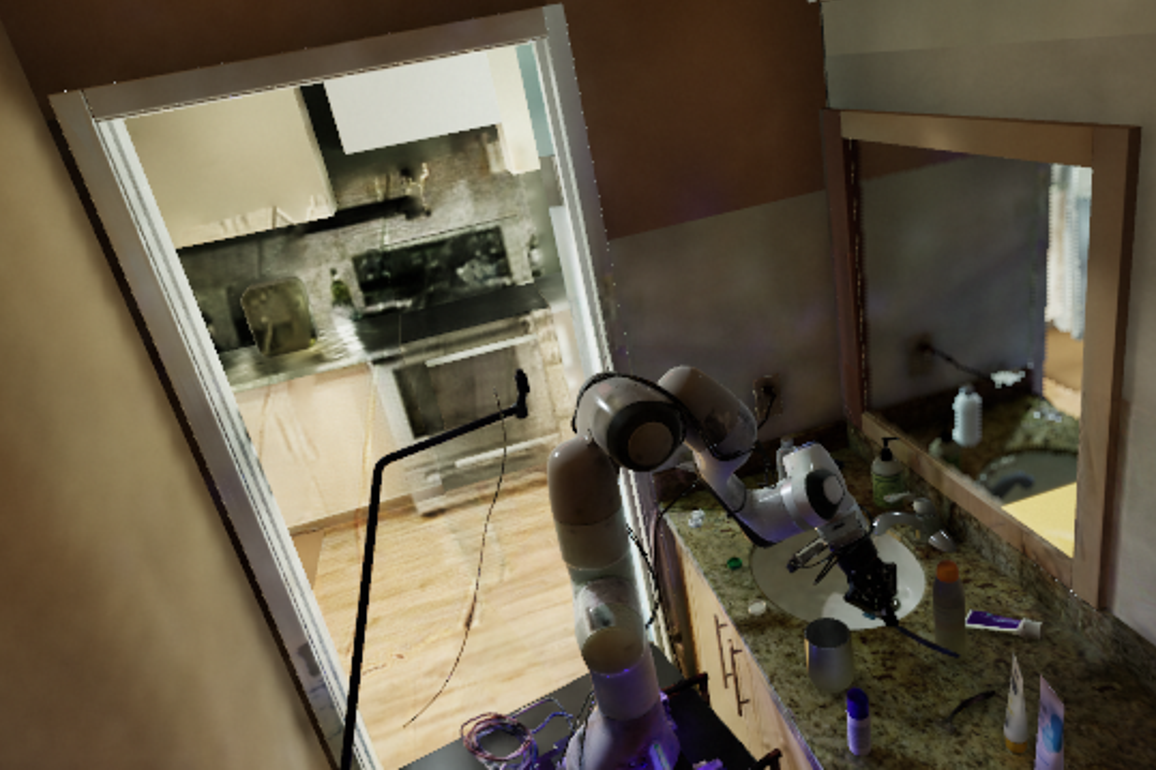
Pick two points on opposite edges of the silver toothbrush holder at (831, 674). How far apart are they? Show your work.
Actual span ≈ 12.5 cm
Edge pixels: (824, 618), (834, 692)
Span in pixels = √((834 - 824)² + (692 - 618)²) = 75 px
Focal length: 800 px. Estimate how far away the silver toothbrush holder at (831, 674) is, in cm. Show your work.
Distance = focal length · actual span / span in pixels = 800 · 12.5 / 75 = 133.3 cm
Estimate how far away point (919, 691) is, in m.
1.383
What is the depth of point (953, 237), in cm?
152.1
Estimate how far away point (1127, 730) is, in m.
1.245
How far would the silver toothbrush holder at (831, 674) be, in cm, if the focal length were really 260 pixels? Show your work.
Distance = focal length · actual span / span in pixels = 260 · 12.5 / 75 = 43.3 cm
